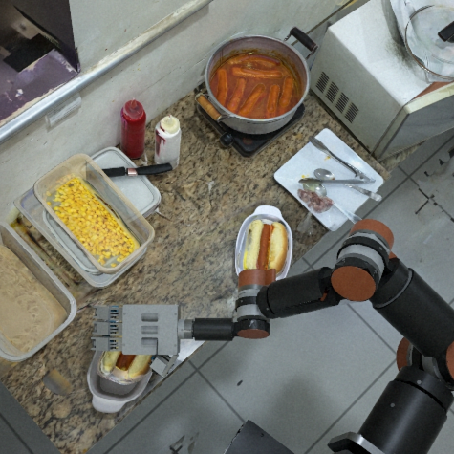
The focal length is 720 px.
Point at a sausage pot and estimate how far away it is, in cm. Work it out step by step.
Position in the image: (219, 56)
Opposite edges: (210, 57), (307, 93)
Size in the image = √((307 - 210)² + (93 - 57)²) = 103 px
Actual size ≈ 26.5 cm
Depth = focal length × actual size / size in the image = 720 × 26.5 / 103 = 185.2 cm
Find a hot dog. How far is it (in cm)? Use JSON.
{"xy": [278, 258], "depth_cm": 176.4}
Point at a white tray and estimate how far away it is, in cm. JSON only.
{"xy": [290, 179], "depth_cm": 193.0}
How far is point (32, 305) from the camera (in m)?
1.68
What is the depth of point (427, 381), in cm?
142.7
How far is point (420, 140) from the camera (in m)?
2.20
